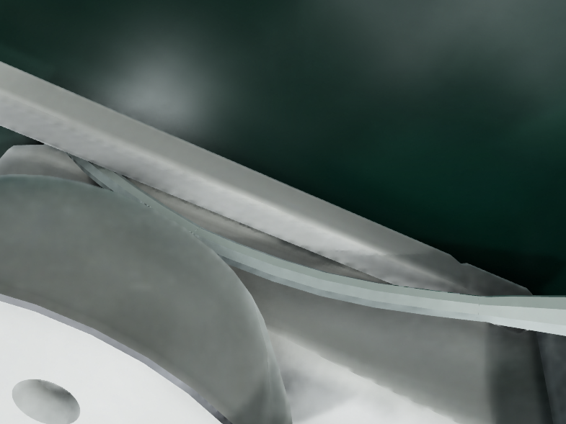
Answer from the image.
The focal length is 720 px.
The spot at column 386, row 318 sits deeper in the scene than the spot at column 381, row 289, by 3.0 cm.
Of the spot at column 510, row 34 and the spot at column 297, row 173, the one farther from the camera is the spot at column 297, row 173.
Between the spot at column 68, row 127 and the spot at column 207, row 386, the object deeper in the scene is the spot at column 68, row 127.
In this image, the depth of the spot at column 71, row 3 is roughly 13.7 cm.
